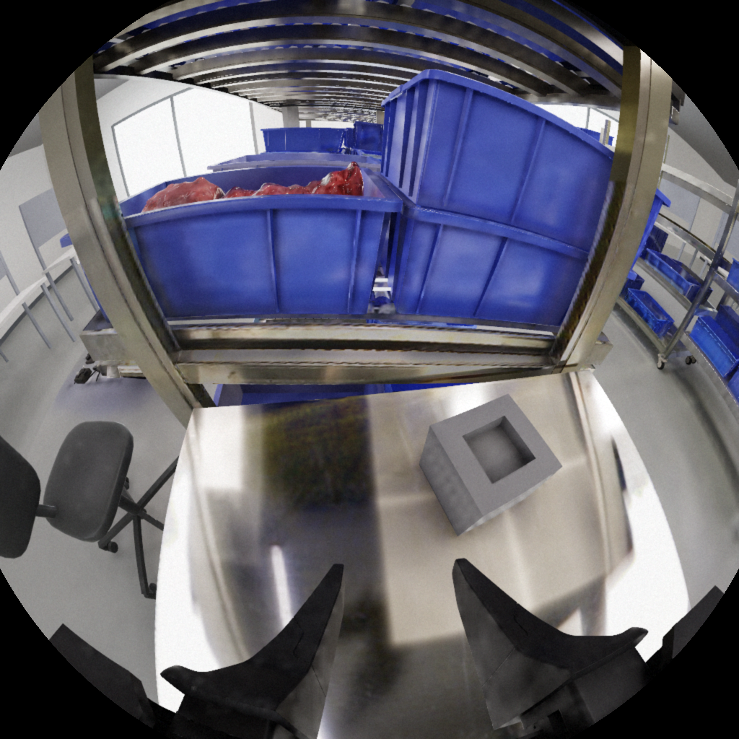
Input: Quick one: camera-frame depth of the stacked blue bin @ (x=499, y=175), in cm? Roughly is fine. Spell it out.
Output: Twenty-seven centimetres
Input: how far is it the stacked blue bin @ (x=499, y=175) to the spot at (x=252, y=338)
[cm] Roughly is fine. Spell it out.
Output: Thirty-eight centimetres
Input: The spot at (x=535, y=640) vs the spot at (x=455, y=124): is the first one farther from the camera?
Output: No
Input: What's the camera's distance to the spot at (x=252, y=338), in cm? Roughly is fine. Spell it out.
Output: Thirty-six centimetres
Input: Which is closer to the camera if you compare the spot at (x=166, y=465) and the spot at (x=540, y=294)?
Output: The spot at (x=540, y=294)
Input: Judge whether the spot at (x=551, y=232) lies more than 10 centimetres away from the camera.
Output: Yes
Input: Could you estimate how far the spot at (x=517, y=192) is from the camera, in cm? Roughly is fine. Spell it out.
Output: Twenty-nine centimetres
